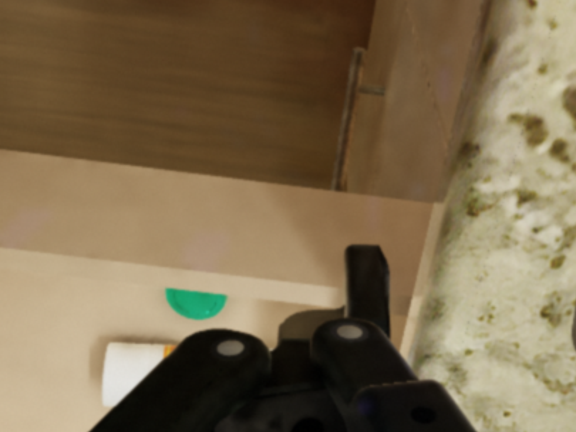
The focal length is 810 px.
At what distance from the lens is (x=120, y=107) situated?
1118 millimetres

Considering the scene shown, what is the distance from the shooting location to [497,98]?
8.52 inches

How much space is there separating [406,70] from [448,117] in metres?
0.199

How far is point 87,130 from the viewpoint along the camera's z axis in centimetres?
113.7

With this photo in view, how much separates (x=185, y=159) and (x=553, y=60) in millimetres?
969

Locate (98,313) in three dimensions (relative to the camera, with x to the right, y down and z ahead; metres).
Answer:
(-0.101, 0.052, 0.435)

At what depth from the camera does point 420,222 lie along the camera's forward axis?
1.258ft

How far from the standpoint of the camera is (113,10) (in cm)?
105.3

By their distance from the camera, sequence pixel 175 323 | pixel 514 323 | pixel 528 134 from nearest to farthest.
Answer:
pixel 528 134, pixel 514 323, pixel 175 323

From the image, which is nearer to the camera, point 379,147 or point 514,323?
point 514,323

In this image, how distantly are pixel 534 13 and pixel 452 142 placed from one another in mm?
51

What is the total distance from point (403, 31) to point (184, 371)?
0.569 metres

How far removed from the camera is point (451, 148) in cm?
24.4

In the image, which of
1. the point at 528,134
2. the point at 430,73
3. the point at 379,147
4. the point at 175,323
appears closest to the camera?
the point at 528,134

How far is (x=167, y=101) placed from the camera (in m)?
1.110

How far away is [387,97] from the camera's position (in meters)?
0.702

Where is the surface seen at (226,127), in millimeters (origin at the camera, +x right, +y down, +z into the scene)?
(-84, -122, 1124)

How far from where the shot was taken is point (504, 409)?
26.6 cm

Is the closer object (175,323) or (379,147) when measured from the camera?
(175,323)

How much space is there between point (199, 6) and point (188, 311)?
70.1 cm

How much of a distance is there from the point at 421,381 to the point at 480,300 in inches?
5.77

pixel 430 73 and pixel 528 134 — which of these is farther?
pixel 430 73

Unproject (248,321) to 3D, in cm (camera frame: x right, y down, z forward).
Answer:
(-2.1, 5.7, 43.3)
